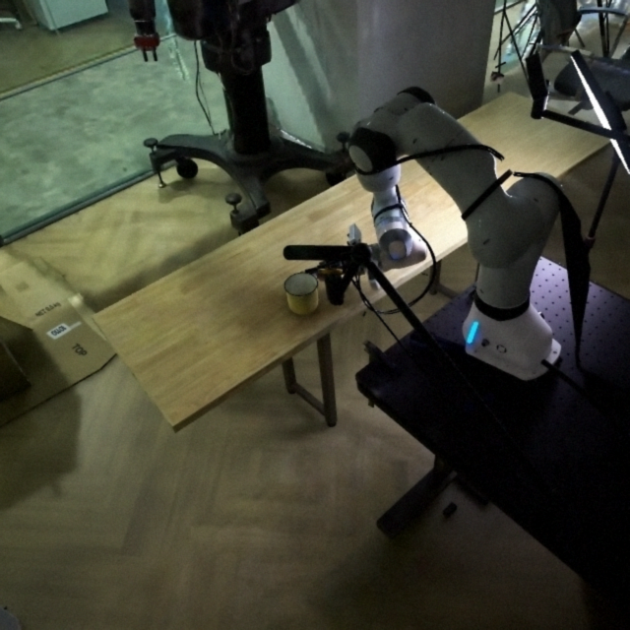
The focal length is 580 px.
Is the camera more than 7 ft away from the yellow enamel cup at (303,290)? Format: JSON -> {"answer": false}
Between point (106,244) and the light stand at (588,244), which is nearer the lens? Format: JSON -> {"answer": "light stand at (588,244)"}
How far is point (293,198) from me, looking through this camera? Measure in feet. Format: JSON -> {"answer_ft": 10.7}
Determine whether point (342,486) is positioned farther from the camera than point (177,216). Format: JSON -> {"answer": false}
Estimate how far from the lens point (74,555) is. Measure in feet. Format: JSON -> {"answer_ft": 6.4}
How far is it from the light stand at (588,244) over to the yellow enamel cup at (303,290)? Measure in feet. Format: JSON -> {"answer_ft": 3.0}
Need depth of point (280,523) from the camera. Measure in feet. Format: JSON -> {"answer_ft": 6.5}
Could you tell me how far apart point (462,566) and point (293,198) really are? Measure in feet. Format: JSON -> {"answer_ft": 6.9}
